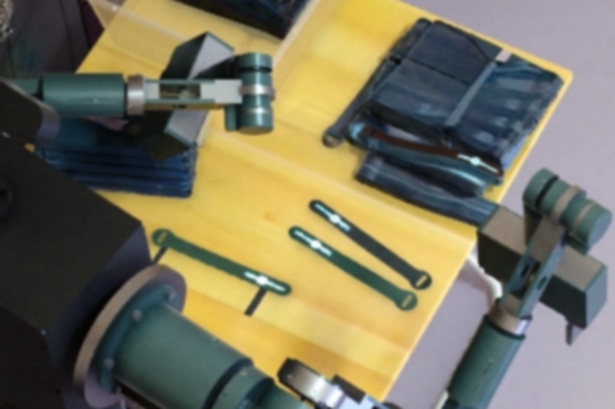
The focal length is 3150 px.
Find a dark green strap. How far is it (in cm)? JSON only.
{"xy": [309, 242], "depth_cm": 409.0}
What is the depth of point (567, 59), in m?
4.84
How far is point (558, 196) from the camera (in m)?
3.43
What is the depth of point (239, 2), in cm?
422.7
